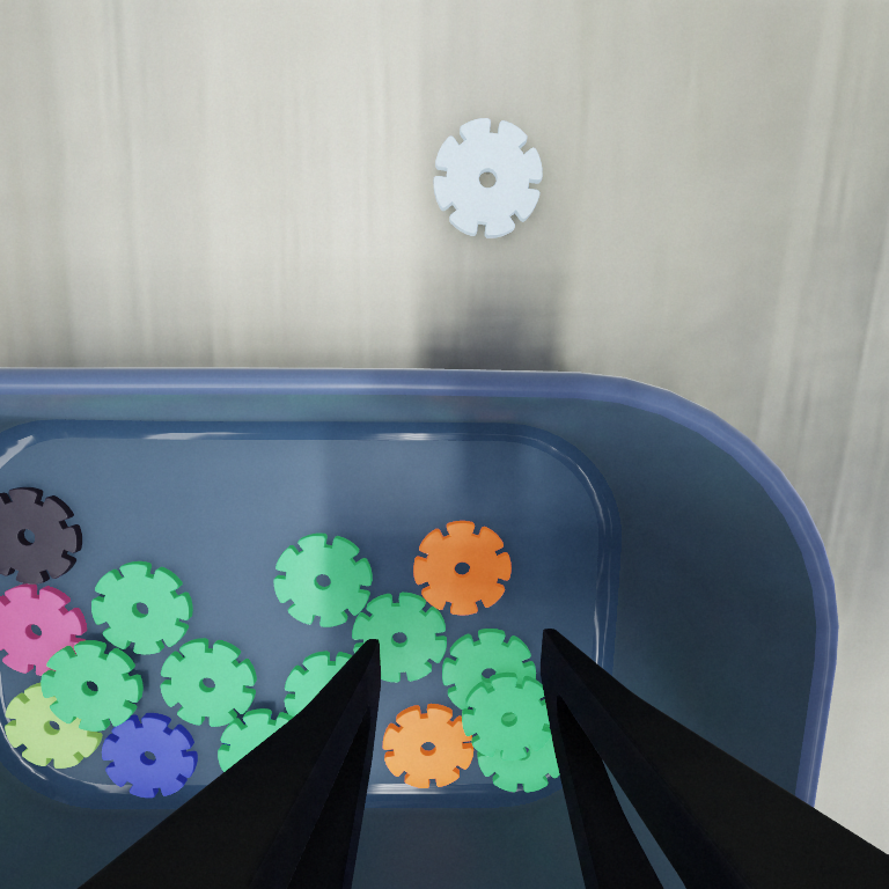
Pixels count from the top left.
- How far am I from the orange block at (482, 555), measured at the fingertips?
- Estimated at 1.4 in.
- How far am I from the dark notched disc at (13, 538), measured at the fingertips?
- Estimated at 5.9 in.
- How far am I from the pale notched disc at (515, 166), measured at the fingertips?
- Estimated at 5.5 in.
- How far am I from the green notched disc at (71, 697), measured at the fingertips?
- Estimated at 5.5 in.
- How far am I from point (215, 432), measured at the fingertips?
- Estimated at 4.0 in.
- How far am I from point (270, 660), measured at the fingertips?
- Estimated at 3.1 in.
